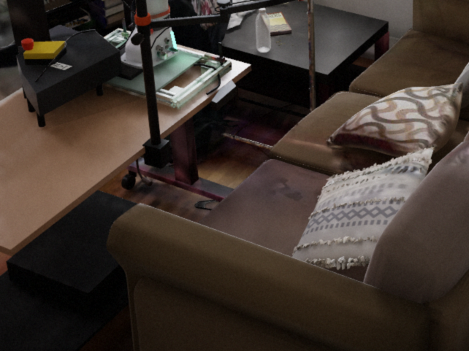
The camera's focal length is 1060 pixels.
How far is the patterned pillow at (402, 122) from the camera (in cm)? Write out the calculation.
Real size ≈ 45.3 cm
Endpoints: (338, 128), (458, 117)
Size in pixels = √((458 − 338)² + (128 − 117)²) = 121 px
Distance = focal length × real size / size in pixels = 1060 × 45.3 / 121 = 396.8 cm
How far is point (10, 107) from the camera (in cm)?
365.7
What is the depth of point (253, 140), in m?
4.792
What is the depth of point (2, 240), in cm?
304.2
